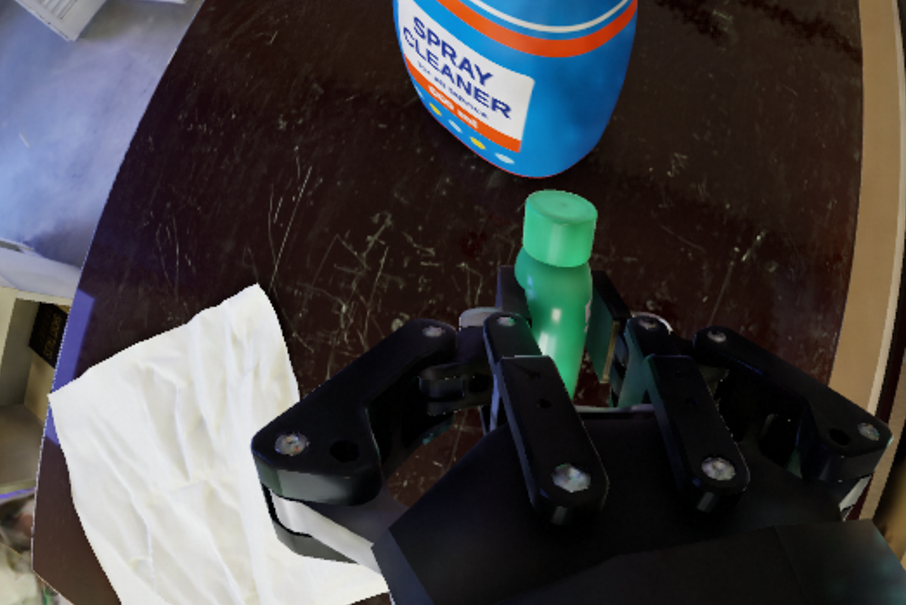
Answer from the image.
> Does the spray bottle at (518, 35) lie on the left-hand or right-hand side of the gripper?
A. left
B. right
A
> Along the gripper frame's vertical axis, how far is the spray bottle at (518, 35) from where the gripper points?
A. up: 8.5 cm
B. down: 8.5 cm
A
